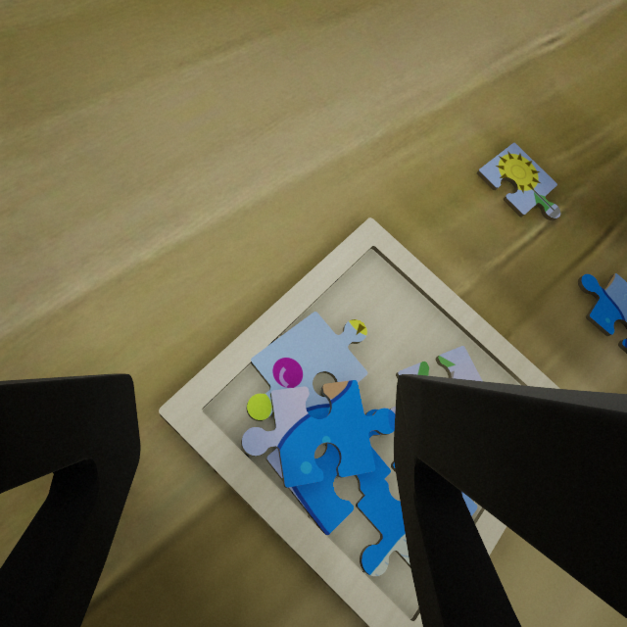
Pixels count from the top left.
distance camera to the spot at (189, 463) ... 15.2 cm
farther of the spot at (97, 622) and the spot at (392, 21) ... the spot at (392, 21)
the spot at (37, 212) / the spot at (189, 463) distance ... 10.3 cm
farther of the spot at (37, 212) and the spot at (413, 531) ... the spot at (37, 212)
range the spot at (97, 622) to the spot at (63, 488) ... 9.8 cm
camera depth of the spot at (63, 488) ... 6.2 cm
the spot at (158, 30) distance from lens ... 21.4 cm
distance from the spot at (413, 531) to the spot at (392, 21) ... 26.5 cm
